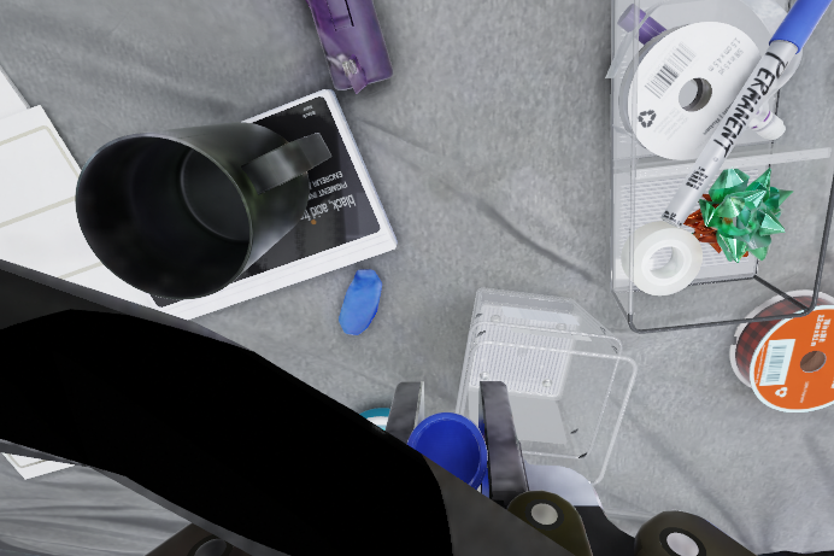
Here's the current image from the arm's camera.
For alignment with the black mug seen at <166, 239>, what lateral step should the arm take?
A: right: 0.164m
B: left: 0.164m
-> B
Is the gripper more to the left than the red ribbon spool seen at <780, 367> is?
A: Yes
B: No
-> A
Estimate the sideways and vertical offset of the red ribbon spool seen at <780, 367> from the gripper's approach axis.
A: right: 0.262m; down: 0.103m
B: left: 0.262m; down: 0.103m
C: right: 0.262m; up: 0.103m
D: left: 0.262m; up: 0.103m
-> A
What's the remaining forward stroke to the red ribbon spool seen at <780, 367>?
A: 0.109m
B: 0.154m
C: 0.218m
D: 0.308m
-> C
